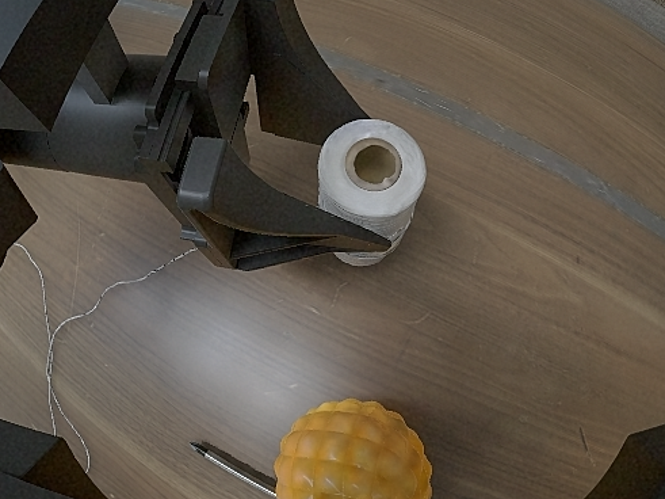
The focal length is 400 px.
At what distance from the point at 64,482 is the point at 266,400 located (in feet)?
0.74

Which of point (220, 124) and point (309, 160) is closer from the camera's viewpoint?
point (220, 124)

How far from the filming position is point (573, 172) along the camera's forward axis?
290mm

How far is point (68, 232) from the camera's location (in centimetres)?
29.9

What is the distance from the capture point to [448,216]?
11.26 inches

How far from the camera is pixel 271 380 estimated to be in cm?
26.4

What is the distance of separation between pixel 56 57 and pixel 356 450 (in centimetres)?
19.1

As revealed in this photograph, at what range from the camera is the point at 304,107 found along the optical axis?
0.18m

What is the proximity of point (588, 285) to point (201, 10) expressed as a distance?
1.002ft

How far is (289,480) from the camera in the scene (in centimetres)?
18.1

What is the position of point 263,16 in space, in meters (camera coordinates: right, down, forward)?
(-0.026, -0.085, 0.130)

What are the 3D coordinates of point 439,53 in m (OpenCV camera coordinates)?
(0.094, -0.175, 0.324)

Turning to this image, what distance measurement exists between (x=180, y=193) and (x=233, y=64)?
62mm

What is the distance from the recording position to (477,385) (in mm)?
255

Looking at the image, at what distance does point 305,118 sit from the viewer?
194 millimetres

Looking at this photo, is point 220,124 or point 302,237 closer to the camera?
point 220,124

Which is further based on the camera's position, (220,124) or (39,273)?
(39,273)
